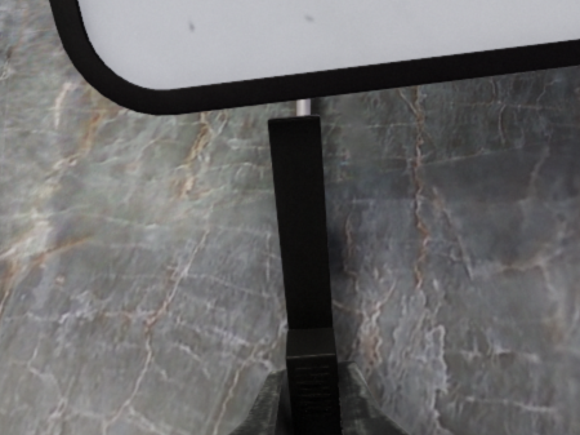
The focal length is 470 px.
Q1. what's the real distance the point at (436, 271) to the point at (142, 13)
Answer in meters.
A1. 0.120 m

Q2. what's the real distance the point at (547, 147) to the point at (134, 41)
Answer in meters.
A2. 0.153 m

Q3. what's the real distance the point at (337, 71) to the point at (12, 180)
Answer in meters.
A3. 0.149 m

